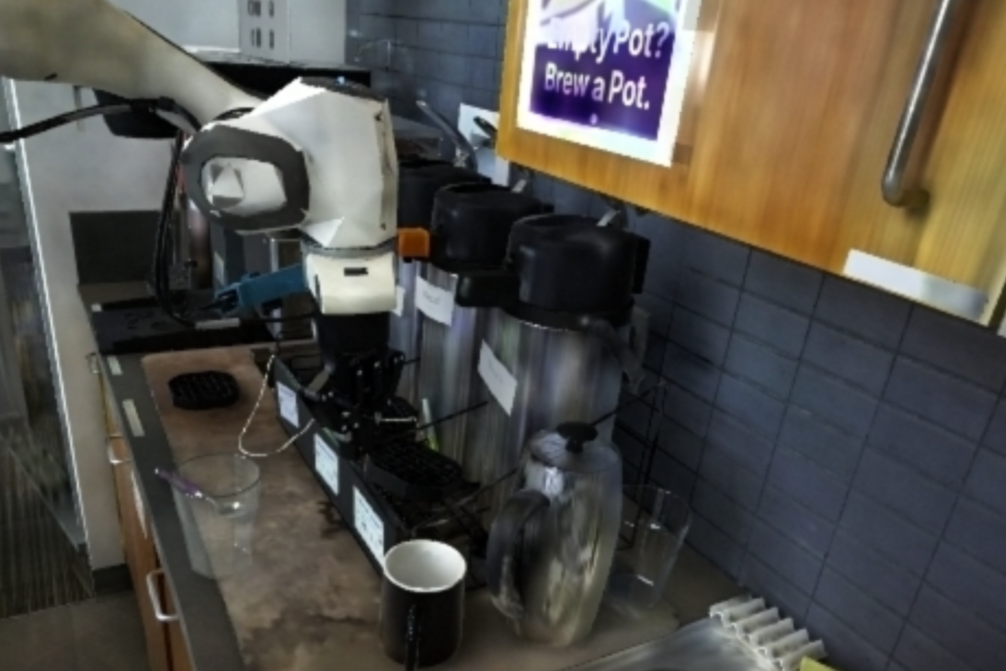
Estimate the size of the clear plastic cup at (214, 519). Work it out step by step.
Real span: about 13.8 cm
Endpoints: (214, 453), (214, 578)
Apparent span = 578 - 453 = 125 px
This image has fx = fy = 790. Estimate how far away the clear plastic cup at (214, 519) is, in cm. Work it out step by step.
Distance from the camera = focal length * real span / apparent span = 790 * 13.8 / 125 = 87.2 cm
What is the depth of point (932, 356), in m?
0.703
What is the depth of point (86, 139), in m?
1.597
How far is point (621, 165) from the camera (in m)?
0.567
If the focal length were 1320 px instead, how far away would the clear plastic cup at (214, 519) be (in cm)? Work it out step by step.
Distance from the camera = focal length * real span / apparent span = 1320 * 13.8 / 125 = 145.7 cm
